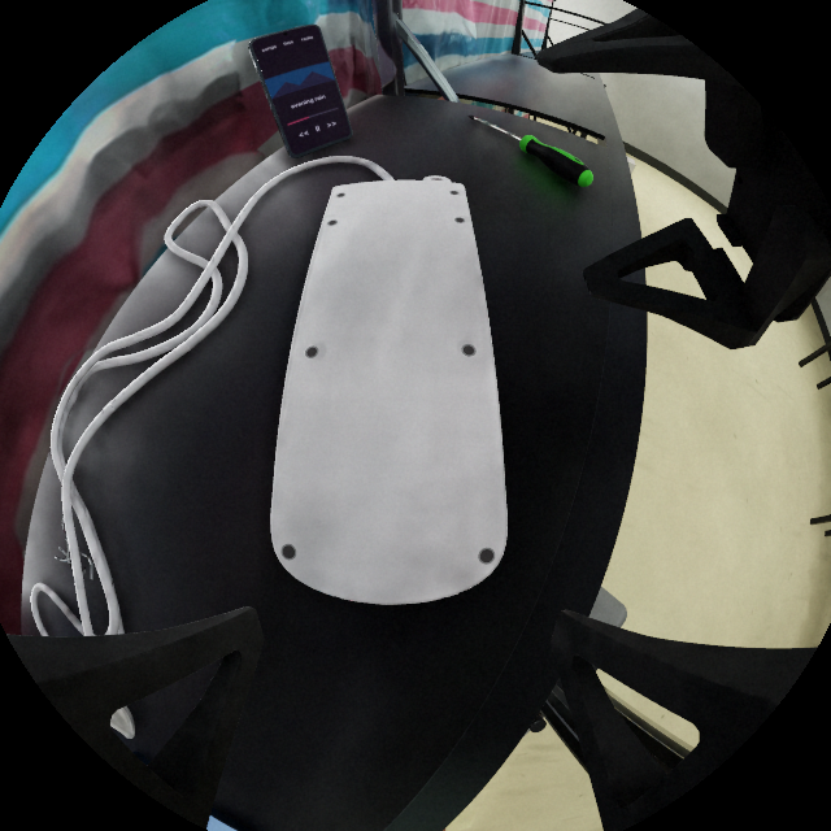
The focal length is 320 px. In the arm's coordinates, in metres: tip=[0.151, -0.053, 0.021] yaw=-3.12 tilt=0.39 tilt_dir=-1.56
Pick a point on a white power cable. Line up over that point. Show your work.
White power cable: pixel (185, 342)
Going straight down, the gripper lands at: (408, 596)
Error right in the picture ~ -0.142 m
Error up in the picture ~ 0.130 m
Picture right, in the arm's axes = (cos(yaw), sin(yaw)) = (cos(-3.12), sin(-3.12)) = (-1.000, -0.022)
Picture up, in the arm's axes = (-sin(yaw), cos(yaw)) = (0.022, -1.000)
Move = error right * picture right + error up * picture up = -0.142 * (-1.000, -0.022) + 0.130 * (0.022, -1.000) = (0.145, -0.127) m
New position = tip + move = (0.151, -0.053) + (0.145, -0.127) = (0.296, -0.180) m
Distance to move = sqrt(0.145**2 + (-0.127)**2) = 0.193 m
Lined up before moving (within 0.02 m)? 0.193 >= 0.02, so no
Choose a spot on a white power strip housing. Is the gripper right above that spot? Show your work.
White power strip housing: pixel (403, 366)
Going straight down, the gripper lands at: (408, 596)
Error right in the picture ~ -0.002 m
Error up in the picture ~ 0.097 m
Picture right, in the arm's axes = (cos(yaw), sin(yaw)) = (cos(-3.12), sin(-3.12)) = (-1.000, -0.022)
Picture up, in the arm's axes = (-sin(yaw), cos(yaw)) = (0.022, -1.000)
Move = error right * picture right + error up * picture up = -0.002 * (-1.000, -0.022) + 0.097 * (0.022, -1.000) = (0.004, -0.097) m
New position = tip + move = (0.151, -0.053) + (0.004, -0.097) = (0.155, -0.150) m
Distance to move = sqrt(0.004**2 + (-0.097)**2) = 0.097 m
Lined up (within 0.02 m)? 0.097 >= 0.02, so no
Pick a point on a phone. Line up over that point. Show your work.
Phone: pixel (299, 82)
Going straight down, the gripper lands at: (408, 596)
Error right in the picture ~ -0.113 m
Error up in the picture ~ 0.405 m
Picture right, in the arm's axes = (cos(yaw), sin(yaw)) = (cos(-3.12), sin(-3.12)) = (-1.000, -0.022)
Picture up, in the arm's axes = (-sin(yaw), cos(yaw)) = (0.022, -1.000)
Move = error right * picture right + error up * picture up = -0.113 * (-1.000, -0.022) + 0.405 * (0.022, -1.000) = (0.122, -0.403) m
New position = tip + move = (0.151, -0.053) + (0.122, -0.403) = (0.273, -0.456) m
Distance to move = sqrt(0.122**2 + (-0.403)**2) = 0.421 m
Lined up before moving (within 0.02 m)? 0.421 >= 0.02, so no
